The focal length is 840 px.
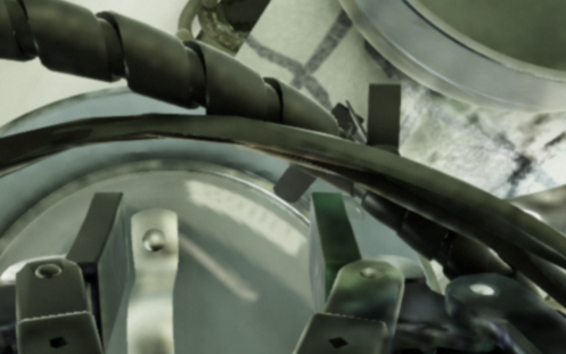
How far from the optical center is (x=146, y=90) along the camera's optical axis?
0.464ft

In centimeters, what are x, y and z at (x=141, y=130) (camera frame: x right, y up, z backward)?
(-2.4, 0.8, -14.2)

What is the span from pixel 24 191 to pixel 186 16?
0.367 ft

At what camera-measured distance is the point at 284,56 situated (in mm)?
337

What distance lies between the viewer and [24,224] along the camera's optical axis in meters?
0.315

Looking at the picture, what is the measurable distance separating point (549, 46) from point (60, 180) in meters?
0.200

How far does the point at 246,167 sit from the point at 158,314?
0.072m

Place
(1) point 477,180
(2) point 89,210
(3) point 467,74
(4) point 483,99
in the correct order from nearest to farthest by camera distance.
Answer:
(2) point 89,210
(3) point 467,74
(4) point 483,99
(1) point 477,180

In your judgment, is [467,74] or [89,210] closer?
[89,210]

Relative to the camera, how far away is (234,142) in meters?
0.143

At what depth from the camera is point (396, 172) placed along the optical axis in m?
0.138

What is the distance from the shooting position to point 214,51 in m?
0.144

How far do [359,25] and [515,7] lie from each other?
0.069m

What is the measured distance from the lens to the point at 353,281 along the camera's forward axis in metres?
0.145

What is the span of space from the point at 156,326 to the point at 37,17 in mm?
163

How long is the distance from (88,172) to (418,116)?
0.132 m

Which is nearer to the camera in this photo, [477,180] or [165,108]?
[165,108]

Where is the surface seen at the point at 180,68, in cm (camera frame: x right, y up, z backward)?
(-1.7, 1.8, -14.0)

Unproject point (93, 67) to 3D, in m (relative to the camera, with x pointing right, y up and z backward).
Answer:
(-0.031, 0.018, -0.137)

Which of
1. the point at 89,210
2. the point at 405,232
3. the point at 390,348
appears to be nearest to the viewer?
the point at 390,348

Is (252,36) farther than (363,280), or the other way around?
(252,36)

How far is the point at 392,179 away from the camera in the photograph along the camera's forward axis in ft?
0.461

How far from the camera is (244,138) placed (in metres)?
0.141
